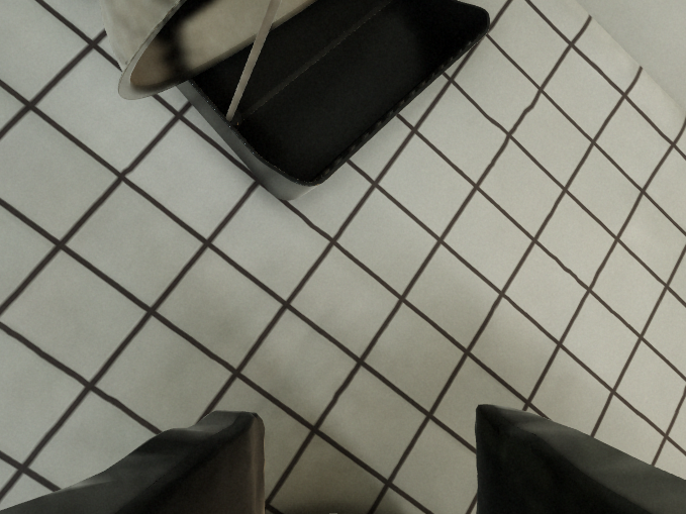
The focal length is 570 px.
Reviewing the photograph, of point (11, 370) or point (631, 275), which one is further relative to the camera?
point (631, 275)

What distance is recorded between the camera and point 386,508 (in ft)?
0.935

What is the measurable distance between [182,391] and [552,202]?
0.230 m

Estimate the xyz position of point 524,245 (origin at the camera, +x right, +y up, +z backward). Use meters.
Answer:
(0.104, 0.006, -0.327)

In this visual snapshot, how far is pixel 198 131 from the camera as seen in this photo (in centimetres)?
27.1

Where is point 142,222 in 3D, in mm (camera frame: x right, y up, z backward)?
(-90, 15, -259)

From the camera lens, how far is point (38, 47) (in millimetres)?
251

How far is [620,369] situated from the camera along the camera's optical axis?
1.122ft

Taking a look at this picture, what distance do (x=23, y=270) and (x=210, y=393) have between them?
9.5cm

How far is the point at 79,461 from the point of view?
0.795 feet

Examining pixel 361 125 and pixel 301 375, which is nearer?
pixel 301 375

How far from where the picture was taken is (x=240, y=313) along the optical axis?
27.0 centimetres

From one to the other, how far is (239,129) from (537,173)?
17.5cm

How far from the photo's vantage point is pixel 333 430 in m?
0.280

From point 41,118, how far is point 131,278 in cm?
7.9

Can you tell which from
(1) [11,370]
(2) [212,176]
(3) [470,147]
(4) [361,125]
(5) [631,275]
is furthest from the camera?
(5) [631,275]

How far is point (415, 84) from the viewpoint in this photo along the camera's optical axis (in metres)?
0.310
